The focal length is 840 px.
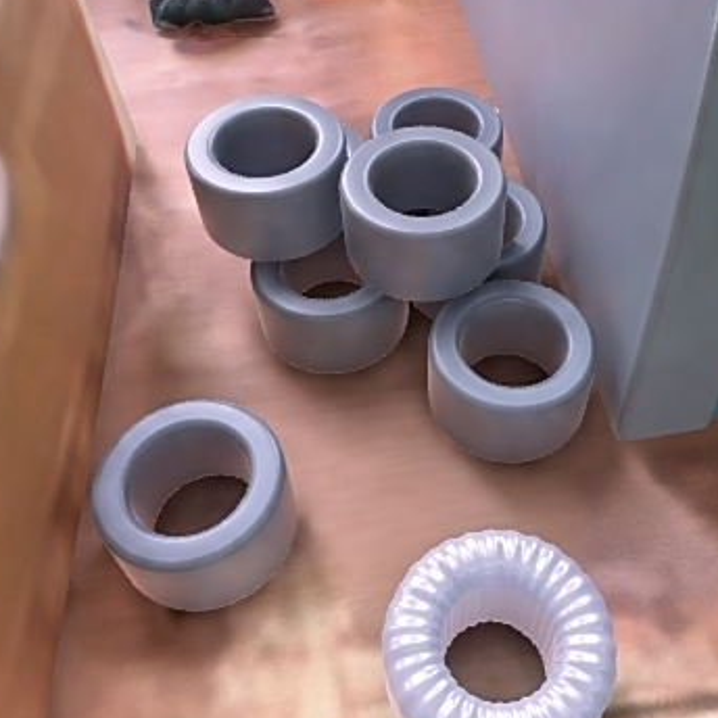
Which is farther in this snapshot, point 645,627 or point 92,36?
point 92,36

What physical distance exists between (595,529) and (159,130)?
0.296m

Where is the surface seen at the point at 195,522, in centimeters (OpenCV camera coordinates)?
(-5.7, 5.7, 30.5)

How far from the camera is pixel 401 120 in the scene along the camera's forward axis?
15.03 inches

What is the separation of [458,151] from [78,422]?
0.558 feet

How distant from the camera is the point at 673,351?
26.8cm

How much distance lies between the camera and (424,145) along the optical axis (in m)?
0.310

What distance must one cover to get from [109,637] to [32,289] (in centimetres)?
11.6

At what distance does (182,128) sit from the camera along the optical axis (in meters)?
0.437

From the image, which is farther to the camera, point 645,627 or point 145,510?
point 145,510

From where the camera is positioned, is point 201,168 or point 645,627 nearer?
point 645,627

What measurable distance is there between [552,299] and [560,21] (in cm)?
10.3

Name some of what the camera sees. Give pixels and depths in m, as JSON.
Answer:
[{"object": "white ribbed ring", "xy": [579, 650], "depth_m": 0.227}]

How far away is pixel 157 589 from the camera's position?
27.2cm

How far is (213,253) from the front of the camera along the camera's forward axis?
0.382 meters

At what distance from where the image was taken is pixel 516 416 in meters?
0.281

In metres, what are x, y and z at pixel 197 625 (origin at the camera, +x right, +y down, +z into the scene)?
(-0.052, 0.086, 0.284)

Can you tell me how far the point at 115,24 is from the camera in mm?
499
